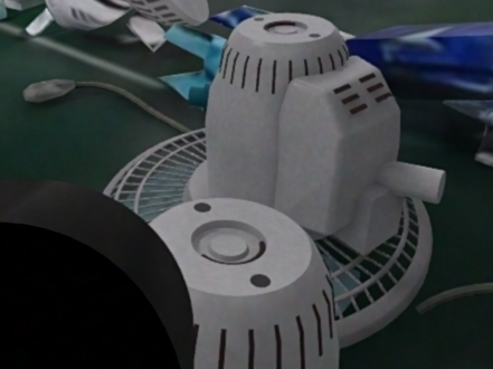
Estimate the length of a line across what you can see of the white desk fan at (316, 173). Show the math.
Real size: about 17.6 cm
Opposite edges: (188, 89), (431, 248)
Size in the image = sqrt((431 - 188)^2 + (248 - 89)^2) = 290 px
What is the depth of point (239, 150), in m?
0.341
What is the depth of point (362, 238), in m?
0.345
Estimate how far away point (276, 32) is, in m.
0.346
